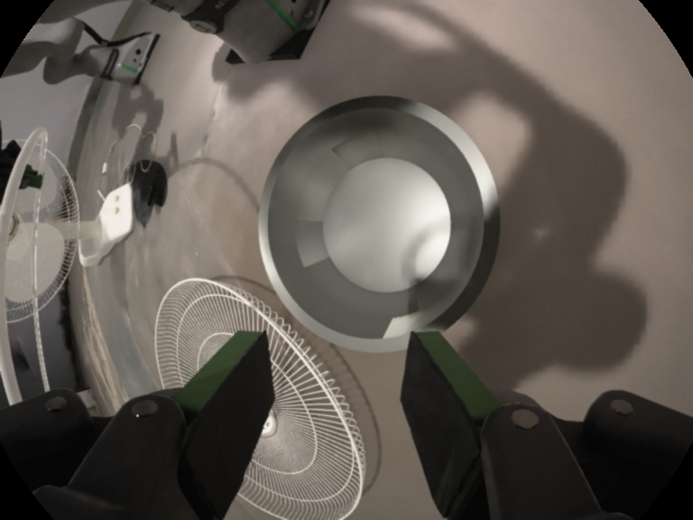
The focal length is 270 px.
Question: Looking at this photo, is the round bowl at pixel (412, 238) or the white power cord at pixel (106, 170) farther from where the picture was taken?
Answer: The white power cord

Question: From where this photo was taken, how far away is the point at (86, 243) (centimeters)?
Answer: 64.9 cm

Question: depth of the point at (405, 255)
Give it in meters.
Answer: 0.260 m

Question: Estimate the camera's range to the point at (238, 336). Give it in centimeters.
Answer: 6.7 cm

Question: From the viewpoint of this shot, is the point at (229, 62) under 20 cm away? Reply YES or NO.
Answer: NO

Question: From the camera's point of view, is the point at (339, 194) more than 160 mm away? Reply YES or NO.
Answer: YES

